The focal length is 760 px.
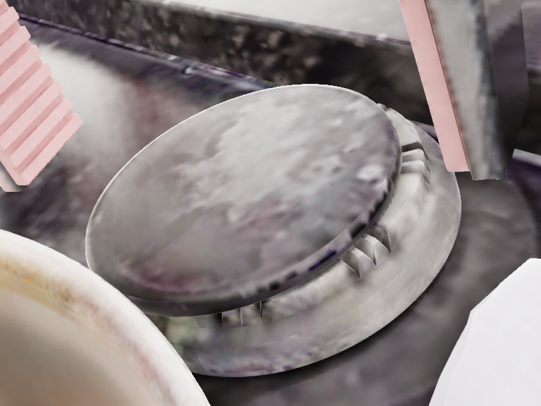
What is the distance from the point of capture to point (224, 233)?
0.474 feet

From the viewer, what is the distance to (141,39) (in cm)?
28.4

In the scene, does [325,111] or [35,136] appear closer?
[35,136]

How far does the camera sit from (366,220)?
13.7 cm

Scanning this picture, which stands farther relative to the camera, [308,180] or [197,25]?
[197,25]

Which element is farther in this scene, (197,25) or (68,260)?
(197,25)

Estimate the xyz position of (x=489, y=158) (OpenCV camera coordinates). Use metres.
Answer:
(0.027, -0.006, 0.096)

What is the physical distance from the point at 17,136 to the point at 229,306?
0.05 meters

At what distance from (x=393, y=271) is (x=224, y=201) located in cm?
3.7

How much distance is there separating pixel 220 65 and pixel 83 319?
0.451ft

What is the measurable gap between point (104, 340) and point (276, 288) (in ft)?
0.10

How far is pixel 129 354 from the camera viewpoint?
4.65 inches

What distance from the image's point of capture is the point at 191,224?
151 mm

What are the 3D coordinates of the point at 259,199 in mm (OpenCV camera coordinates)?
(-2, -1, 149)

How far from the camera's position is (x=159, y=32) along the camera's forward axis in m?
0.27

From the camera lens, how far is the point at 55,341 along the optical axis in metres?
0.14

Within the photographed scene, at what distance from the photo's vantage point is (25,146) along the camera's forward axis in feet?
0.47

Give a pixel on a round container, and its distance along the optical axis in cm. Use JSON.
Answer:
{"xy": [150, 230], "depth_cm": 15.4}
